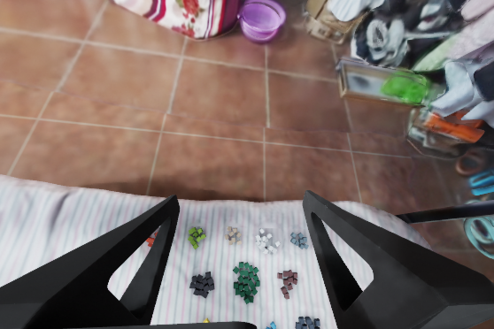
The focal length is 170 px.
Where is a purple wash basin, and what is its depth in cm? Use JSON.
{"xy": [260, 20], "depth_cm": 137.5}
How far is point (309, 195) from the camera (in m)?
0.107
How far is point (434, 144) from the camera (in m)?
1.148
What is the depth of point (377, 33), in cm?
123.0
